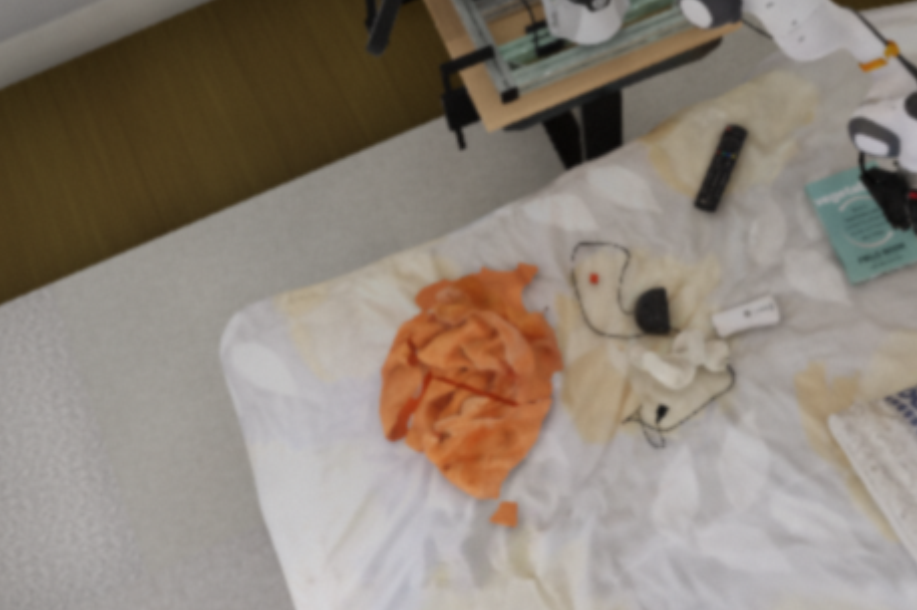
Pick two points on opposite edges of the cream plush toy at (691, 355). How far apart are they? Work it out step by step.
Real size ~ 17.6 cm
Endpoints: (646, 371), (728, 343)
Size in pixels = sqrt((728 - 646)**2 + (371 - 343)**2) = 87 px
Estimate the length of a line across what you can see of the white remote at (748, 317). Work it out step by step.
Real size ~ 13.3 cm
Endpoints: (716, 330), (778, 307)
Size in pixels = sqrt((778 - 716)**2 + (330 - 307)**2) = 66 px
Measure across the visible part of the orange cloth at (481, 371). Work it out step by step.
Real size ~ 33.7 cm
Endpoints: (395, 335), (551, 401)
Size in pixels = sqrt((551 - 395)**2 + (401 - 335)**2) = 169 px
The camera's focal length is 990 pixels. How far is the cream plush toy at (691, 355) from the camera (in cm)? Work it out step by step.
Distance = focal length * real size / size in pixels = 990 * 17.6 / 87 = 200.3 cm
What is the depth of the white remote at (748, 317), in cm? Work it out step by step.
Distance = focal length * real size / size in pixels = 990 * 13.3 / 66 = 199.5 cm
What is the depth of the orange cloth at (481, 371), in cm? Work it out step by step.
Distance = focal length * real size / size in pixels = 990 * 33.7 / 169 = 197.4 cm
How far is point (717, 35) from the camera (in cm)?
222.8
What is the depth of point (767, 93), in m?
2.171
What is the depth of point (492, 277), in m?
2.080
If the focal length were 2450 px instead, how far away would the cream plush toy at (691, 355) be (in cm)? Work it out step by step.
Distance = focal length * real size / size in pixels = 2450 * 17.6 / 87 = 495.6 cm
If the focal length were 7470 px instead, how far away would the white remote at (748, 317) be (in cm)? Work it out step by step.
Distance = focal length * real size / size in pixels = 7470 * 13.3 / 66 = 1505.3 cm
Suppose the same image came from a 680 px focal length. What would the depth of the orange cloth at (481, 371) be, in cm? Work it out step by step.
Distance = focal length * real size / size in pixels = 680 * 33.7 / 169 = 135.6 cm
